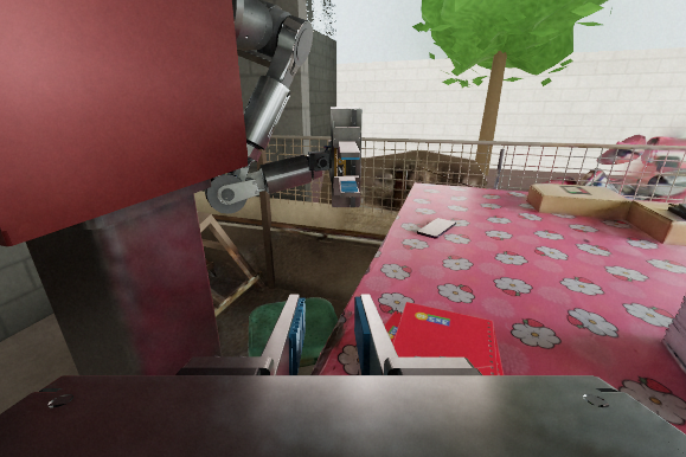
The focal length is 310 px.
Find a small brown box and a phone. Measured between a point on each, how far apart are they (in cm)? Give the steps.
Small brown box: pixel (662, 230), depth ≈ 95.0 cm
Phone: pixel (437, 229), depth ≈ 104.5 cm
Offset in the image plane ≈ 64.7 cm
Depth offset = 104.5 - 95.0 = 9.5 cm
Distance = sqrt(offset in the image plane^2 + depth offset^2) = sqrt(64.7^2 + 9.5^2) = 65.4 cm
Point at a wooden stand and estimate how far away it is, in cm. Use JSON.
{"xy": [230, 246], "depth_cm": 197.3}
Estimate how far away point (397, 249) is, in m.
0.928
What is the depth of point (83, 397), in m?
0.074
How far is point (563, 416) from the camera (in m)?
0.068
